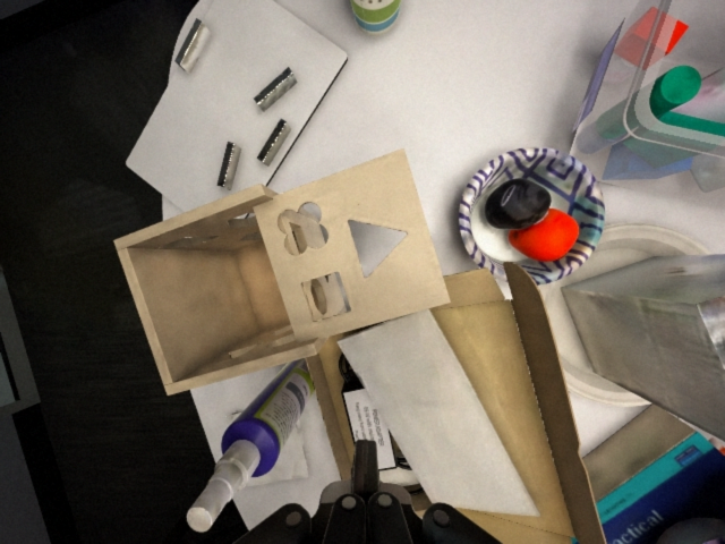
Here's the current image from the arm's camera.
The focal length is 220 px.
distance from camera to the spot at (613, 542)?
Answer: ~26.0cm
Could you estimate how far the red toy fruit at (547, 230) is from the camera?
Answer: ~23.4cm
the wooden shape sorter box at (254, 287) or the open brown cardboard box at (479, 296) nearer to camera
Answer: the open brown cardboard box
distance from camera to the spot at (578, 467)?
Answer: ~18.2cm
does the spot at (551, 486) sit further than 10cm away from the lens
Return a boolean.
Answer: true
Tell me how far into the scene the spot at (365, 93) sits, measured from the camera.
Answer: ~29.7cm
